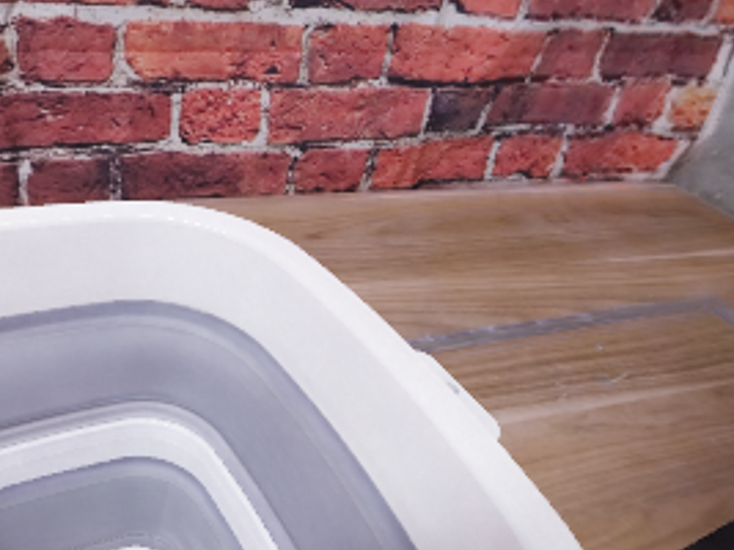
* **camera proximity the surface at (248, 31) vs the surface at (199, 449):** The surface at (199, 449).
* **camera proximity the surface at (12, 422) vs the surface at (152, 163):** The surface at (12, 422).
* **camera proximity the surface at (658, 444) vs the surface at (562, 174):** The surface at (658, 444).
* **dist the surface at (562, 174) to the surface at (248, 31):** 49.6 cm.
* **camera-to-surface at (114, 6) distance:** 51.0 cm.
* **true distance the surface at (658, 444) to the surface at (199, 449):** 37.4 cm.
